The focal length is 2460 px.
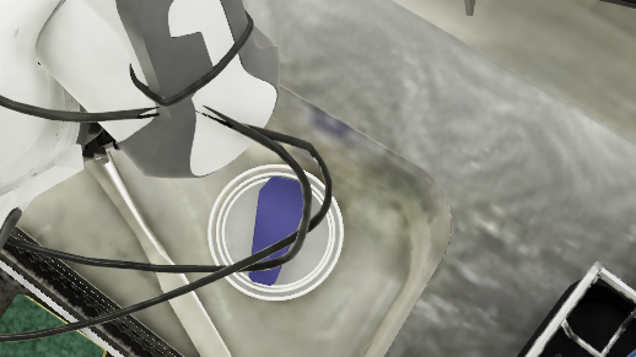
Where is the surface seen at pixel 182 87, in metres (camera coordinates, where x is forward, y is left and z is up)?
(1.241, 0.068, 0.046)

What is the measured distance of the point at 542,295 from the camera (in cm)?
149.3

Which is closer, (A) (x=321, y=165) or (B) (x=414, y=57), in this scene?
(A) (x=321, y=165)

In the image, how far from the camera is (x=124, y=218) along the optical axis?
1.666 meters

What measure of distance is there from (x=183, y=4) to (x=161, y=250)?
0.500m

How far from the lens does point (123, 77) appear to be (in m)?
1.298

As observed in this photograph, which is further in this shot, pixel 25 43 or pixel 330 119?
pixel 330 119

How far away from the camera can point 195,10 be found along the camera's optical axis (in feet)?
3.895

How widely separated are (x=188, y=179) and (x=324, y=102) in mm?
182

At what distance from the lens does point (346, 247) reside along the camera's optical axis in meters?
1.651

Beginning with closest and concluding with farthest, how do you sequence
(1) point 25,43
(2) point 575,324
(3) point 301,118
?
(1) point 25,43
(2) point 575,324
(3) point 301,118

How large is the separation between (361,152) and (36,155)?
268 millimetres

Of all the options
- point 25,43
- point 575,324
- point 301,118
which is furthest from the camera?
point 301,118

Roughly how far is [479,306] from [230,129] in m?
0.260

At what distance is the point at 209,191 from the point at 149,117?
42.9cm

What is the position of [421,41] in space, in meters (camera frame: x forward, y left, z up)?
(1.513, -0.064, 0.084)

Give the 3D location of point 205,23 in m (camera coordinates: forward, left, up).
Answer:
(1.205, 0.055, 0.076)

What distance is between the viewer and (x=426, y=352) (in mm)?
1496

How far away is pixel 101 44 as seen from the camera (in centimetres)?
130.1

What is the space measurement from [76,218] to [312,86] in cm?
23.7

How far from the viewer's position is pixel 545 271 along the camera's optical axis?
1.494 metres

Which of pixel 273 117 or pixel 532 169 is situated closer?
pixel 532 169

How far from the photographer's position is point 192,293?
1.652 metres
